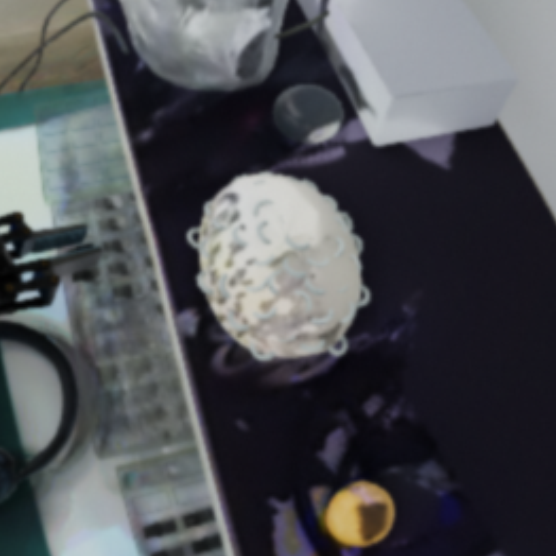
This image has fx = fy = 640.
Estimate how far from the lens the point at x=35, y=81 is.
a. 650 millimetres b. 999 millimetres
b
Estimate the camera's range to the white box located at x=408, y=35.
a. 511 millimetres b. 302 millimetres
a
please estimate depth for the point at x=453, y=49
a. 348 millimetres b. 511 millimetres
b
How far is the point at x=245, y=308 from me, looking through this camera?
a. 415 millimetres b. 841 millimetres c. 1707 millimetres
a
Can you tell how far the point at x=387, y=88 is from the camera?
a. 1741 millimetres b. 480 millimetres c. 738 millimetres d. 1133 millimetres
b
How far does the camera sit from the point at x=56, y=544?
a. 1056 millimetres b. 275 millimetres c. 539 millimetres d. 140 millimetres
c
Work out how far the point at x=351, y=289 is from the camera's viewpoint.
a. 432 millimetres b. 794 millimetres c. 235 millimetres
a
